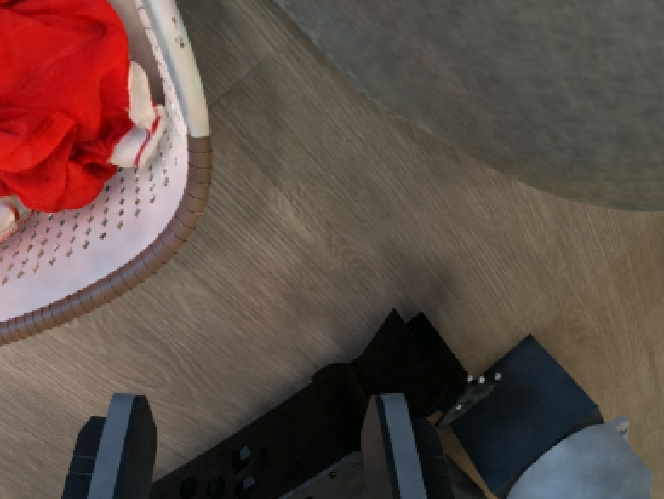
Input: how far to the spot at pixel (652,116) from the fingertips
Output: Distance is 11.3 cm.
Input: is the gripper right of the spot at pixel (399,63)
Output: no
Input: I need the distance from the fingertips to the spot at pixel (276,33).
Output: 30.9 cm, roughly.
